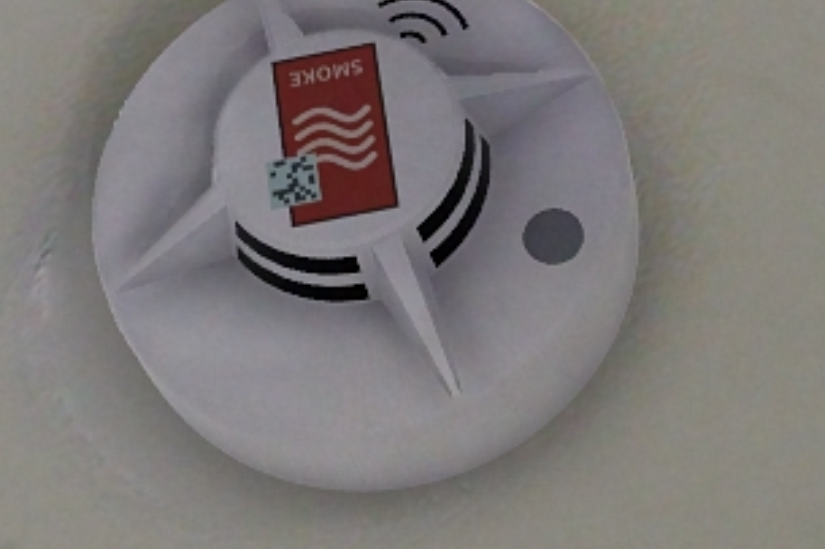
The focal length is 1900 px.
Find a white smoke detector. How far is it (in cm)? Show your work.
Pixel: (336, 263)
Endpoints: (129, 344), (613, 102)
Size in pixels = sqrt((613 - 129)^2 + (344 - 102)^2) = 541 px
Actual size ≈ 9.3 cm
Distance = focal length * actual size / size in pixels = 1900 * 9.3 / 541 = 32.7 cm
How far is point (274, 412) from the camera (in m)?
0.316
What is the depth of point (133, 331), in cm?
32.5
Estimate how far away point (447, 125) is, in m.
0.313
